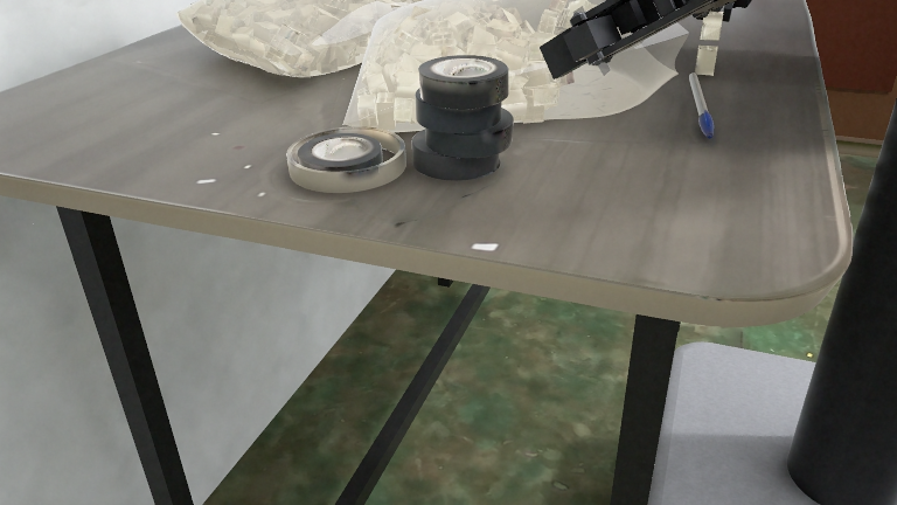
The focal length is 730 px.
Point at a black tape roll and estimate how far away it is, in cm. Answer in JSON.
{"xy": [310, 156], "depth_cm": 51.0}
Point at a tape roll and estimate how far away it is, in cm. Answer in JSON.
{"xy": [395, 166], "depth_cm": 51.3}
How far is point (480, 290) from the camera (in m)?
1.441
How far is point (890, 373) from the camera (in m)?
0.766
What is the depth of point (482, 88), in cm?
46.9
